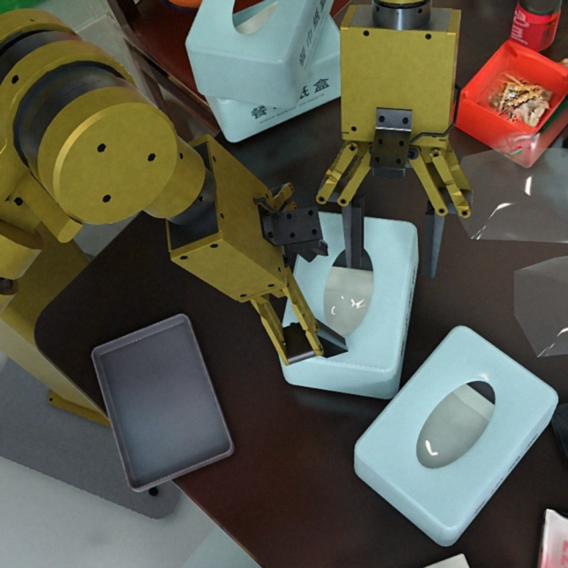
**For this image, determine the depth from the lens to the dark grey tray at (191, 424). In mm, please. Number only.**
810

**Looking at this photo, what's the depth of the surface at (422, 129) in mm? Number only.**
631

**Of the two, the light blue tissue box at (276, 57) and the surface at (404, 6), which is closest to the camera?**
surface at (404, 6)

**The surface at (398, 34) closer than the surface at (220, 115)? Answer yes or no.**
yes

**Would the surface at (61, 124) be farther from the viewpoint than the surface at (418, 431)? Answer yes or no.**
no

